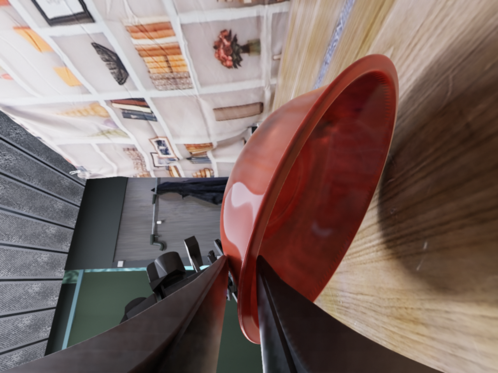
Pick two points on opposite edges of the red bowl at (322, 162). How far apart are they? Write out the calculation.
Actual size ~ 10.7 cm
Opposite edges: (237, 314), (367, 55)
Apparent size = sqrt((367 - 237)**2 + (314 - 55)**2) = 290 px
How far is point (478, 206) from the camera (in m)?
0.112
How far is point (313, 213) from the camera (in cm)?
20.2
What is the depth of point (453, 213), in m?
0.126
